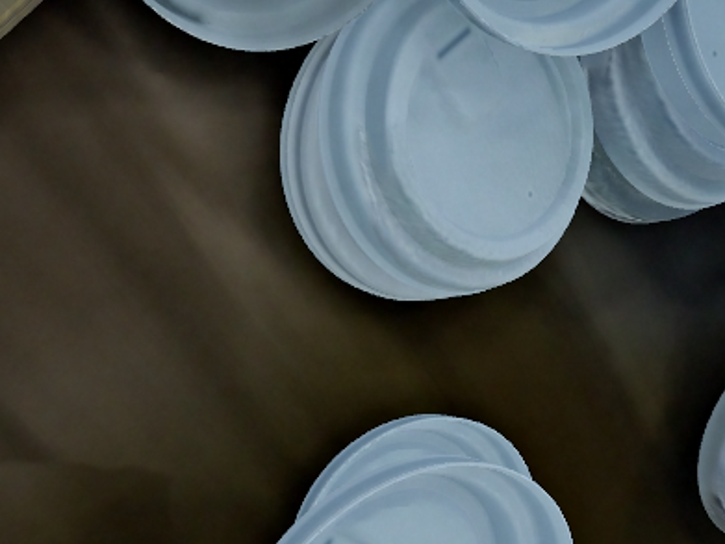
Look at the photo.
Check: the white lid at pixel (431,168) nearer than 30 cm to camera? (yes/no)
Yes.

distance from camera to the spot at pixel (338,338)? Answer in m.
About 0.211 m.

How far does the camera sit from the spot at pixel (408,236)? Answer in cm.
About 18.1 cm.

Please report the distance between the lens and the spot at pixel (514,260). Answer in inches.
About 7.9 in.

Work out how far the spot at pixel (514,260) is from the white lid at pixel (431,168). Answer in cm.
About 3.7 cm.

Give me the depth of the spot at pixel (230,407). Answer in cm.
About 19.9 cm.

